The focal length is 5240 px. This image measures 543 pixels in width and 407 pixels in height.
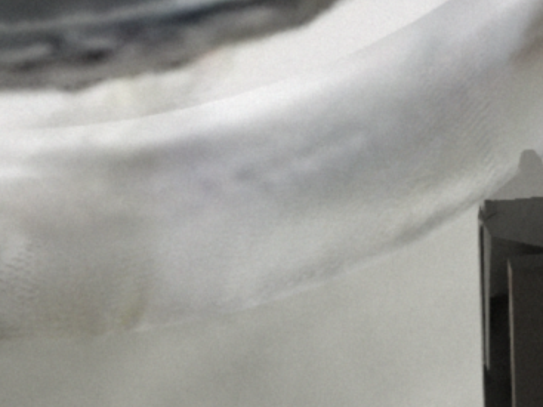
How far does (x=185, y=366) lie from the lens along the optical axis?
1758 millimetres

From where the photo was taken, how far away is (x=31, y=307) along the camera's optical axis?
1756mm

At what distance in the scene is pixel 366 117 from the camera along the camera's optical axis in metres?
1.73

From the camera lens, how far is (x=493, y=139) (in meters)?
1.77

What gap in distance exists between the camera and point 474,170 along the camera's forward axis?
1.77m

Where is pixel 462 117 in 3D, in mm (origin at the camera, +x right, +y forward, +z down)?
(64, 1747, -29)

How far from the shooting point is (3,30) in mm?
1704

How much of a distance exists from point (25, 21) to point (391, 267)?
0.527 ft

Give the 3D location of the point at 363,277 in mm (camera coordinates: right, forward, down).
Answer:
(31, 1773, 25)

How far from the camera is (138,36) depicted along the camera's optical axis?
67.02 inches

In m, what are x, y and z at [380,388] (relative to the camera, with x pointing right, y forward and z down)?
(0.037, 1.749, 0.062)

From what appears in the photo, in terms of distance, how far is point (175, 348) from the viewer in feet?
5.78

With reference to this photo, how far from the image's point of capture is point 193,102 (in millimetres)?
1716
